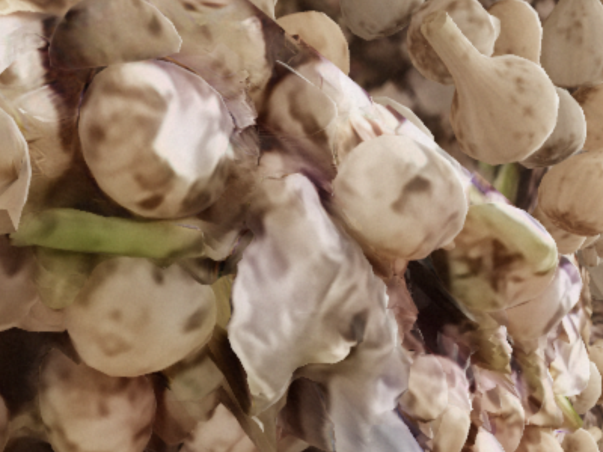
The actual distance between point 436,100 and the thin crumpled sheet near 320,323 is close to 19.9 cm.
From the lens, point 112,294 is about 18.7 cm away.
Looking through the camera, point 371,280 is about 17.4 cm away.
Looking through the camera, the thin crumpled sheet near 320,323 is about 16.3 cm away.
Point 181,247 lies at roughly 18.6 cm from the camera.
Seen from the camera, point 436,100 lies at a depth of 32.9 cm.
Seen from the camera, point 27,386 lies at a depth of 21.3 cm.
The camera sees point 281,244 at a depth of 17.5 cm.
